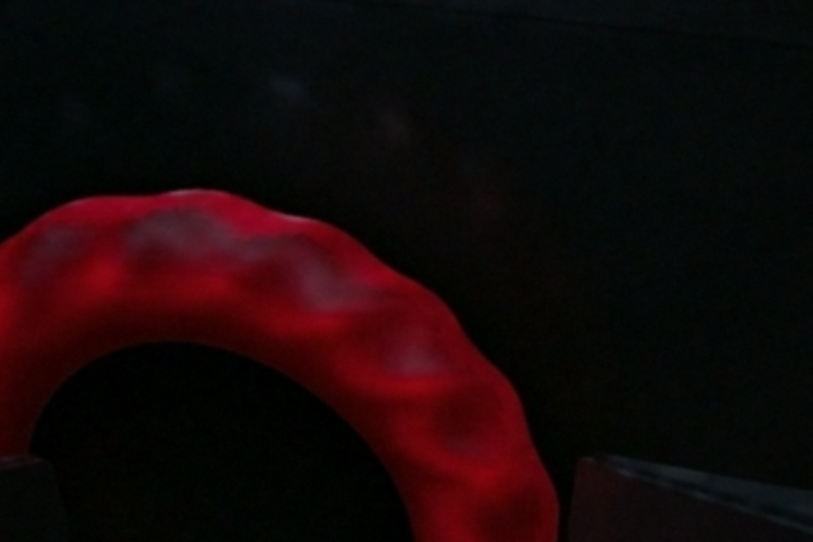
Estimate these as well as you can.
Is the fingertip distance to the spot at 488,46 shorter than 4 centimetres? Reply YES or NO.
NO.
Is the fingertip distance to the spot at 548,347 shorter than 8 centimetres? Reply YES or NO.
YES.
